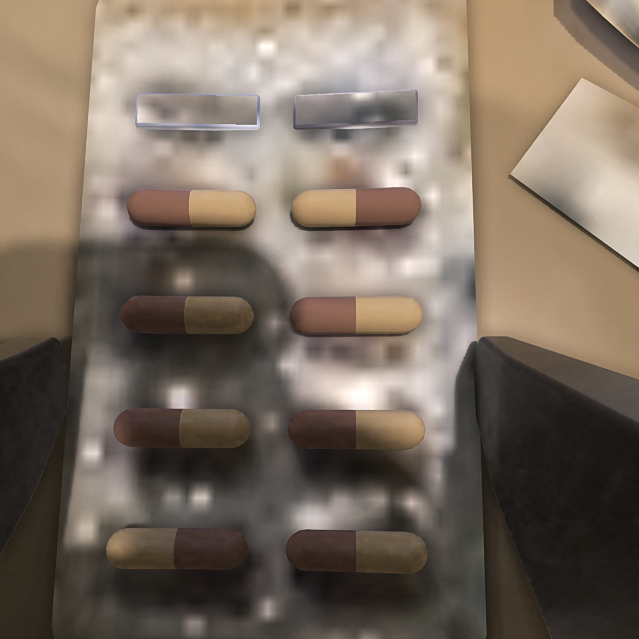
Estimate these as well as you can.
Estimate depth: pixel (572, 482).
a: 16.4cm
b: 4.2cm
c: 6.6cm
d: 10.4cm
c
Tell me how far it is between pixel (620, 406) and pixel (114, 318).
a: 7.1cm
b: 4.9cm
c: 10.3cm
a
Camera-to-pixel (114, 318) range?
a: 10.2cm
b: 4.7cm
a
